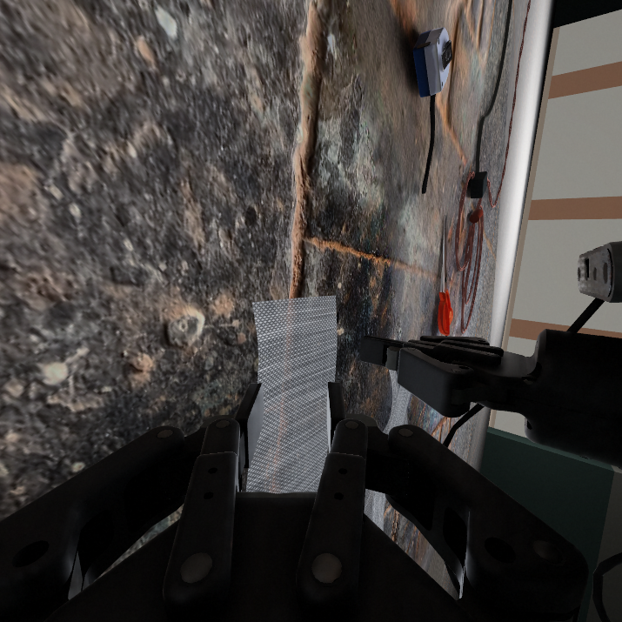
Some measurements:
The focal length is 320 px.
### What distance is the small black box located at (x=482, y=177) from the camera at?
27.0 in

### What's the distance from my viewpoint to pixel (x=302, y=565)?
2.4 in

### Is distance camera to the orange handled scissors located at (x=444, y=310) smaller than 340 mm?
no

